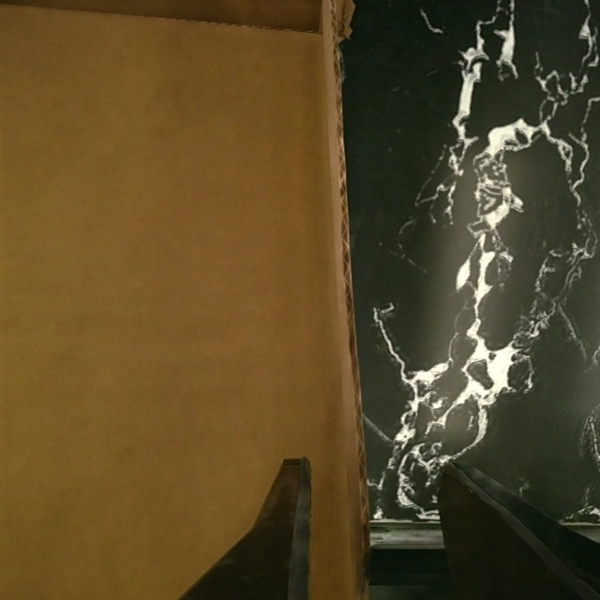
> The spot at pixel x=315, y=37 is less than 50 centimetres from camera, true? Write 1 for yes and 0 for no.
1
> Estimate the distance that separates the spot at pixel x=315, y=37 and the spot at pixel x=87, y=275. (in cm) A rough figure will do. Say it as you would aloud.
Eleven centimetres
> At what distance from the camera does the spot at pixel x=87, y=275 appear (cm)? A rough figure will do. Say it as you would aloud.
Seventeen centimetres
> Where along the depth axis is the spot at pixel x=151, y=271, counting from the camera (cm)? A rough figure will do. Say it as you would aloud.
Seventeen centimetres
